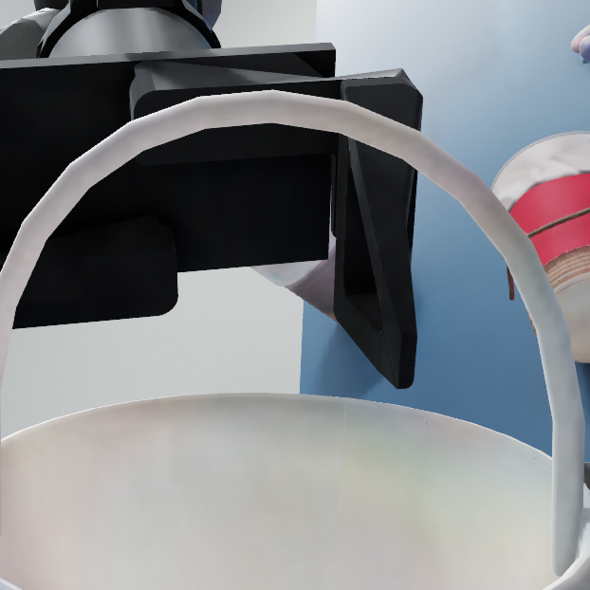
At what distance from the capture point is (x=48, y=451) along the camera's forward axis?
0.488 feet

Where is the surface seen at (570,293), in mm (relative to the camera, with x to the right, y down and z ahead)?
(111, -1, 462)

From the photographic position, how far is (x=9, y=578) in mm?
141

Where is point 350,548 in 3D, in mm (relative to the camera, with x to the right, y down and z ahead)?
(8, 36, 165)

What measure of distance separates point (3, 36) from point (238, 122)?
28.9cm

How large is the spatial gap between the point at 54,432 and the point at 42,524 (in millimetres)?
12

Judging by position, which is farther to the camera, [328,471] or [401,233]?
[401,233]

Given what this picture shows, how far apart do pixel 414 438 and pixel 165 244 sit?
154mm

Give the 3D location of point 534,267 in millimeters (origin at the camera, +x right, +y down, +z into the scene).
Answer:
(25, -3, 119)

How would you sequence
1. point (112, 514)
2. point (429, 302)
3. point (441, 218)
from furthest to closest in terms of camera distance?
point (441, 218)
point (429, 302)
point (112, 514)

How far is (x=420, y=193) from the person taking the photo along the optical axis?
72.1 centimetres

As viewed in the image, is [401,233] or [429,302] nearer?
[401,233]

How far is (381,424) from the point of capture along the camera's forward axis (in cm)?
16.2

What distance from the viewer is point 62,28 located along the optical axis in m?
0.346

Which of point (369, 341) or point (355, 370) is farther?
point (355, 370)

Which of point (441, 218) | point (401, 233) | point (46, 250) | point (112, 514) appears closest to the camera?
point (112, 514)

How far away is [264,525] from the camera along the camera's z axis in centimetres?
16.7

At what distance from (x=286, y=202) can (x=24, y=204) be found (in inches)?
2.87

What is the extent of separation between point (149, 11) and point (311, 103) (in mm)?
237

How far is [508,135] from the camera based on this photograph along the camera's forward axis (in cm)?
68.3

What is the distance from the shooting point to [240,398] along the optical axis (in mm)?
165

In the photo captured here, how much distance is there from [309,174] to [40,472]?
18.4 centimetres

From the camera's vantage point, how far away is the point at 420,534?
16.0 centimetres
